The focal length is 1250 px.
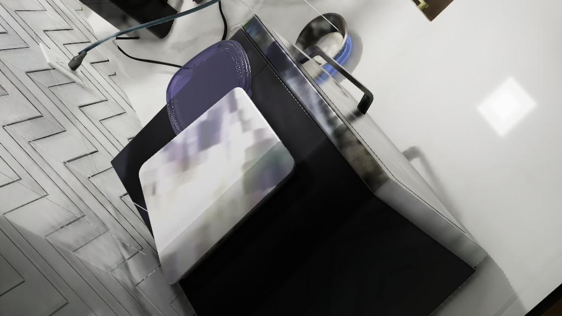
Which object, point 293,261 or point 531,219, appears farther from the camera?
point 531,219

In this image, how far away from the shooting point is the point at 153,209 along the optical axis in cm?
211.1

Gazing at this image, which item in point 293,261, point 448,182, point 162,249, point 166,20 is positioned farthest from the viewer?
point 166,20

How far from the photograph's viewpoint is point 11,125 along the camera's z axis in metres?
2.188

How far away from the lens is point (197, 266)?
203.2 cm

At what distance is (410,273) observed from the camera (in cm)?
202.0

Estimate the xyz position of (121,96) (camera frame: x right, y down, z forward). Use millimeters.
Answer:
(-365, -140, 2870)

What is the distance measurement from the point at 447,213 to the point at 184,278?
44.4cm

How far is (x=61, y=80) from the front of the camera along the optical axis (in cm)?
260.4

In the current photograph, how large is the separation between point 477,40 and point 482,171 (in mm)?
280

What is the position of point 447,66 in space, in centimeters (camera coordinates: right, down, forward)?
(31.1, -17.1, 234.9)

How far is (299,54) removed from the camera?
2.172 meters

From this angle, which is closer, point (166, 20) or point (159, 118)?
point (159, 118)

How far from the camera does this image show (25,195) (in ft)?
6.585

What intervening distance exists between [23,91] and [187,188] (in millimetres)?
472

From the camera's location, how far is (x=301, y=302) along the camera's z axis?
1951 mm

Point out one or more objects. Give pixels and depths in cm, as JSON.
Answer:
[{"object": "baking tray", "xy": [231, 144], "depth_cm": 206.7}]

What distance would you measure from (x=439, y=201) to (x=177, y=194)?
443mm
